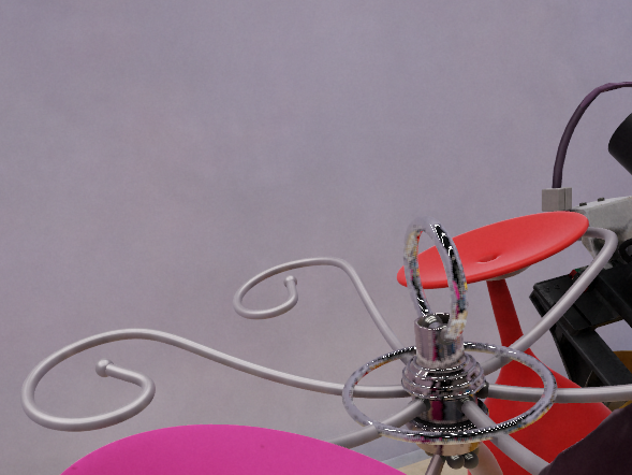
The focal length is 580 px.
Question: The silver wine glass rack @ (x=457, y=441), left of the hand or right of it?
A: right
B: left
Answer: A: right

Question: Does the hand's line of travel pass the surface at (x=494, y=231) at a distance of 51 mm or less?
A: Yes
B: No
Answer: B: No

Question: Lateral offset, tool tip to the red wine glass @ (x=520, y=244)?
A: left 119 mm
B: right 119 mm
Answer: B: right 119 mm

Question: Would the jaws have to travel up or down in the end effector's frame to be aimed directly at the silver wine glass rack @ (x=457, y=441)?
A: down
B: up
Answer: A: down

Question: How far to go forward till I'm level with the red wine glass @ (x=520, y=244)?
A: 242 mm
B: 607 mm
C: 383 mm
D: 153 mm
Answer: D: 153 mm

